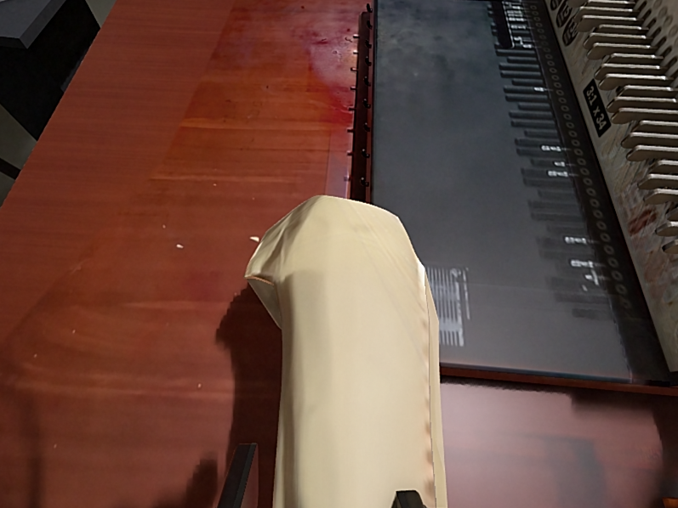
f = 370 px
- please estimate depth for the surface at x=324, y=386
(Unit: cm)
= 11.5
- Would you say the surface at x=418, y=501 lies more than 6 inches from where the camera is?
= nope
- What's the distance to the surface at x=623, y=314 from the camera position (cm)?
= 21.6
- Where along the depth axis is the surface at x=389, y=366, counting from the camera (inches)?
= 4.6
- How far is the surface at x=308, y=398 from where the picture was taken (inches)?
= 4.6
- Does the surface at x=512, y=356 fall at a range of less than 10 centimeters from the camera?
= nope
